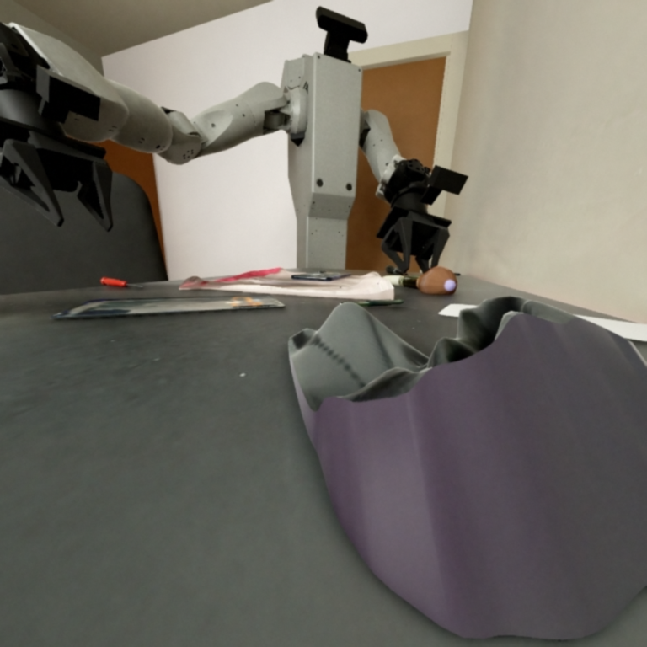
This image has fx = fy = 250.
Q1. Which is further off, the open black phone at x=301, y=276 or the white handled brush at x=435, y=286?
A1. open black phone

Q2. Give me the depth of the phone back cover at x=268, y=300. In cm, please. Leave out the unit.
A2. 25.1

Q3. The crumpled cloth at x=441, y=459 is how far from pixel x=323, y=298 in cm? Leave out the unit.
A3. 24.9

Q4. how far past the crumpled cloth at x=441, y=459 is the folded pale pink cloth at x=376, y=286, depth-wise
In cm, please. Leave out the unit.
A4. 24.6

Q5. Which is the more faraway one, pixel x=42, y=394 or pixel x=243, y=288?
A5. pixel x=243, y=288

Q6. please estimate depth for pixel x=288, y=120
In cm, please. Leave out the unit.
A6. 100.4

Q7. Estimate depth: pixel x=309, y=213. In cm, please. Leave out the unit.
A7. 99.6

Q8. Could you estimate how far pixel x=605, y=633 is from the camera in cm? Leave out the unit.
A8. 3.2

